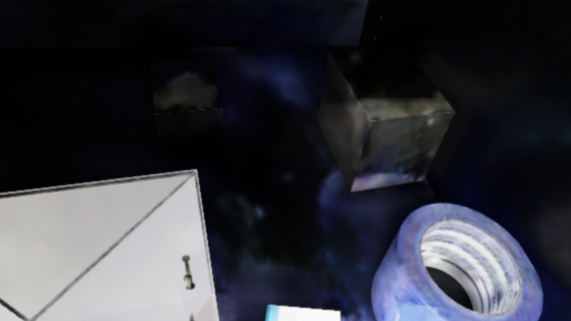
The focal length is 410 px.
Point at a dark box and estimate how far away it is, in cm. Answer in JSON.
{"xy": [359, 105], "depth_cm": 38.7}
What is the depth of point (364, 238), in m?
0.403
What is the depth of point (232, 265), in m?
0.368
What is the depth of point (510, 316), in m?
0.284
